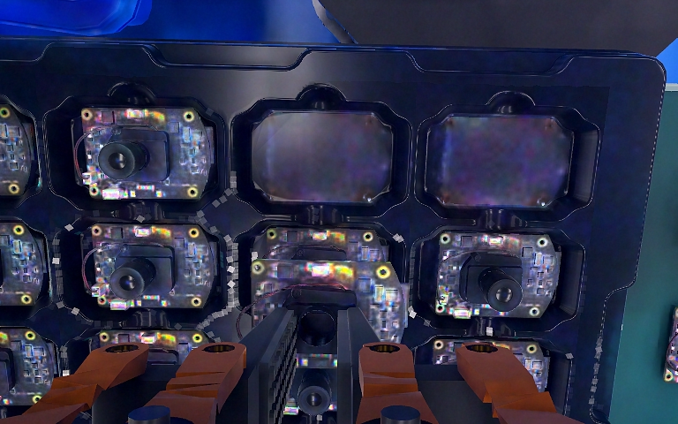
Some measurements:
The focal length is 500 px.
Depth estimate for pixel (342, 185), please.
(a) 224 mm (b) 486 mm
a
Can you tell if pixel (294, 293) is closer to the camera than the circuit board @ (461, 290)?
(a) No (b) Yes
b
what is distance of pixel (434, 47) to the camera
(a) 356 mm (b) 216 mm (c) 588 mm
b
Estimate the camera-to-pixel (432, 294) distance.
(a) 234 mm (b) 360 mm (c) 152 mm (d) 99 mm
a
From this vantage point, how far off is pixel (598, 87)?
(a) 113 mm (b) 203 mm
b
